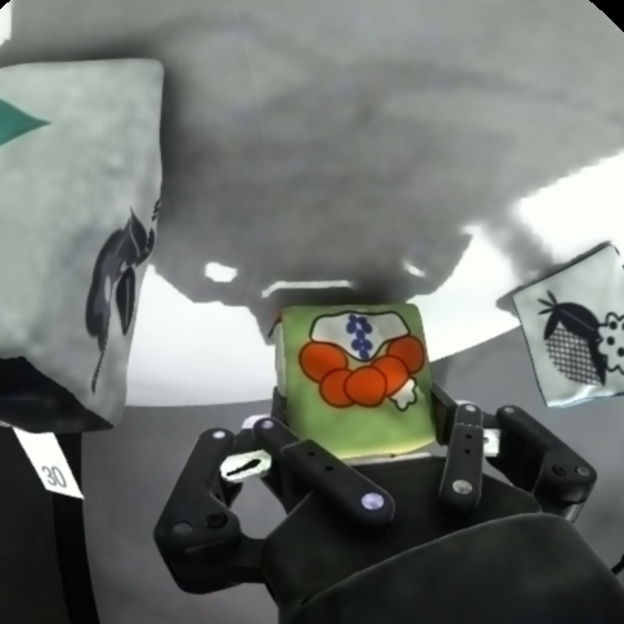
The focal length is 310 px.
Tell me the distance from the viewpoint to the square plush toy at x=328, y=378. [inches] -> 5.6
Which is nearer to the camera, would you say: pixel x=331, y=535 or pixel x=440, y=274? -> pixel x=331, y=535
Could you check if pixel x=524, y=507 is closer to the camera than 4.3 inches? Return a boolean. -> True
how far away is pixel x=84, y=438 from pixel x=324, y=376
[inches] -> 40.9
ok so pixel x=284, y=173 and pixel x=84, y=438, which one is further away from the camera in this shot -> pixel x=84, y=438
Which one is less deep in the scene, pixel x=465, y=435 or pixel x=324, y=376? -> pixel x=465, y=435
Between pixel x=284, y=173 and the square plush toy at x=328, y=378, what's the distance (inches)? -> 3.6
